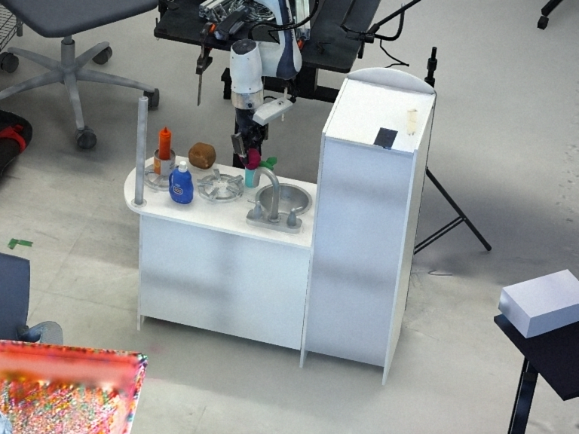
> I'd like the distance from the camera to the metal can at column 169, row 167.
454 centimetres
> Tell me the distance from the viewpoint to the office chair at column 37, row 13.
524 centimetres
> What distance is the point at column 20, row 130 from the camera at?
525 centimetres
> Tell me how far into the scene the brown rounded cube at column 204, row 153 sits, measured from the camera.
460 centimetres
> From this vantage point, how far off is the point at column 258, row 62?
433 centimetres
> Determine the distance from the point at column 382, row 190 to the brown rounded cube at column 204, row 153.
63 centimetres
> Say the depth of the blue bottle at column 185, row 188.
446 centimetres
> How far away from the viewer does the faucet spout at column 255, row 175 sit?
441 centimetres
